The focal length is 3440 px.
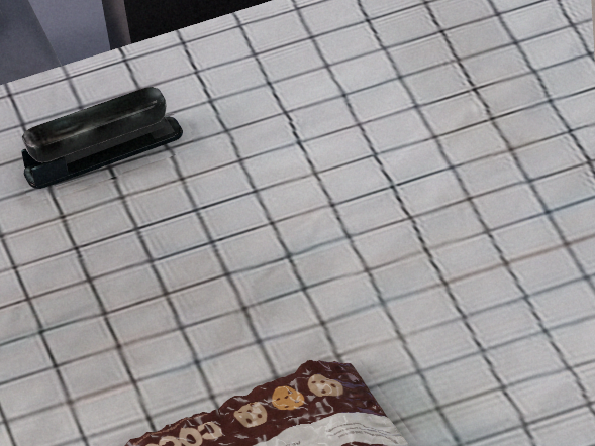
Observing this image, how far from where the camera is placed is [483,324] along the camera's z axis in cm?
244.5

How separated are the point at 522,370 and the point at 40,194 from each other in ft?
1.37

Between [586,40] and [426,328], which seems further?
[586,40]

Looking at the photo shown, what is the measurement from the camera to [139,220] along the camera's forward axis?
2.56 meters

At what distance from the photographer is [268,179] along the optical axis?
2581 millimetres

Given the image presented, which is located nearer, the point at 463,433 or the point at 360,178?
the point at 463,433

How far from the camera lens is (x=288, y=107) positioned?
263.9 cm

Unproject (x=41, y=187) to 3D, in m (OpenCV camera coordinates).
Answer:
(-0.193, -0.027, 2.597)

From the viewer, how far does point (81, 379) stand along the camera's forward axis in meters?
2.44

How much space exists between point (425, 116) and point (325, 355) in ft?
0.86

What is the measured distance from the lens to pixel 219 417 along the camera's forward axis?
2.38m

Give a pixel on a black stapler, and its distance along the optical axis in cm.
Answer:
[127,129], 259.6 cm

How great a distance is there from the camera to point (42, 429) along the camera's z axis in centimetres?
241.3

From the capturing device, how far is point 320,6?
2724mm

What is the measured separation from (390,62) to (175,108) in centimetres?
17.1

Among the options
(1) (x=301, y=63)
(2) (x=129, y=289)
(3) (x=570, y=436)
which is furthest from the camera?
(1) (x=301, y=63)

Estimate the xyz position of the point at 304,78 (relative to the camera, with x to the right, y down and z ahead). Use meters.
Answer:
(0.005, -0.112, 2.662)

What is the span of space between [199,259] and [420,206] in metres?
0.17
